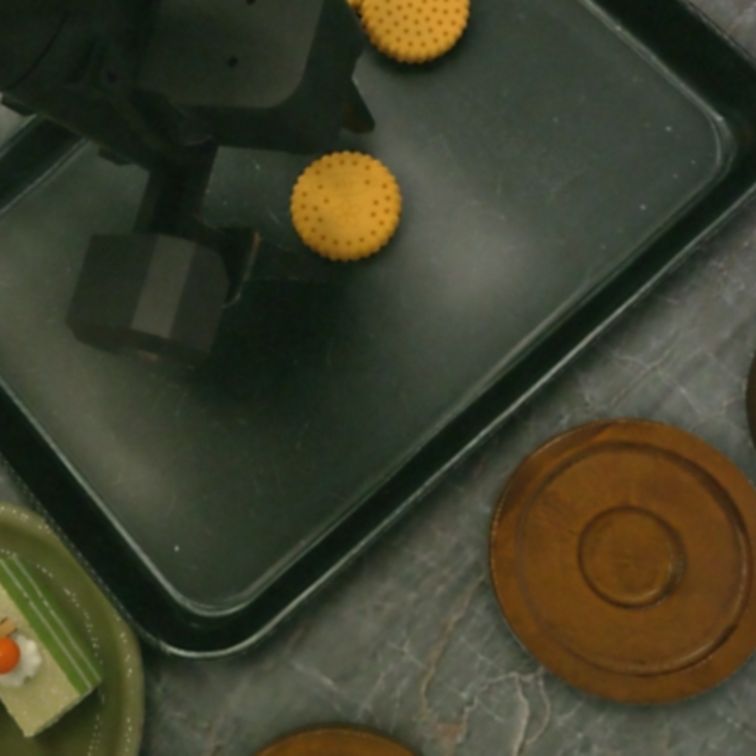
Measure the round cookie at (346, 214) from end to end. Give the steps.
Real size ≈ 4.9 cm
Opposite edges: (346, 151), (346, 260)
Size in pixels = 260 - 151 = 109 px
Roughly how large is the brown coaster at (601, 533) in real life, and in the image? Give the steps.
Real size ≈ 11.0 cm
Opposite edges: (534, 658), (732, 461)
Size in pixels = √((732 - 534)² + (658 - 461)²) = 279 px
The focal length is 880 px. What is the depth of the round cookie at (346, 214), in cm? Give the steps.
Depth = focal length × real size / size in pixels = 880 × 4.9 / 109 = 39.6 cm
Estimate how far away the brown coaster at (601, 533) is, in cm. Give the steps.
Depth = focal length × real size / size in pixels = 880 × 11.0 / 279 = 34.7 cm
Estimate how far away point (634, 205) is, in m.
0.377
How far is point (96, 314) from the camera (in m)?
0.305
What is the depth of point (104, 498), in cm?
38.1
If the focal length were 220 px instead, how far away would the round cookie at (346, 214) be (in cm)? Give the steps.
Depth = focal length × real size / size in pixels = 220 × 4.9 / 109 = 9.9 cm
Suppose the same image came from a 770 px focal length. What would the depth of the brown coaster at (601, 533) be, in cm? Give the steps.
Depth = focal length × real size / size in pixels = 770 × 11.0 / 279 = 30.4 cm
